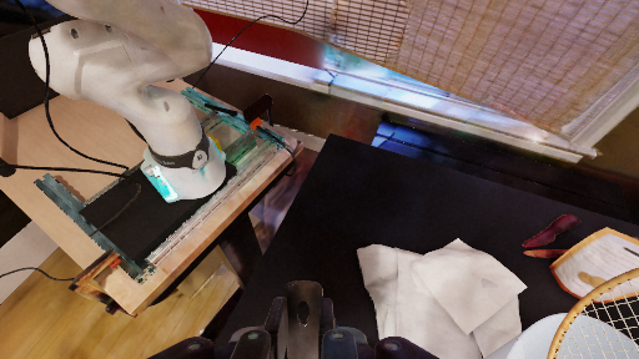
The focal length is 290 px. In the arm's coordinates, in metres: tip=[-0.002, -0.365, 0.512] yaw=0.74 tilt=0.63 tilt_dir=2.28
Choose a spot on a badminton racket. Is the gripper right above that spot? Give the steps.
Badminton racket: pixel (557, 339)
Spot straight below the gripper: below the image
Error right in the image ~ 0.246 m
Error up in the image ~ 0.011 m
Image right, in the arm's axes = (cos(yaw), sin(yaw)) = (cos(0.74), sin(0.74)) = (0.738, 0.674)
Image up, in the arm's axes = (-sin(yaw), cos(yaw)) = (-0.674, 0.738)
Move = error right * image right + error up * image up = 0.246 * (0.738, 0.674) + 0.011 * (-0.674, 0.738) = (0.174, 0.174) m
Target = tip + move = (-0.002, -0.365) + (0.174, 0.174) = (0.172, -0.191) m
Length of the move = sqrt(0.174**2 + 0.174**2) = 0.246 m
Lined up (within 0.02 m)? 0.246 >= 0.02, so no
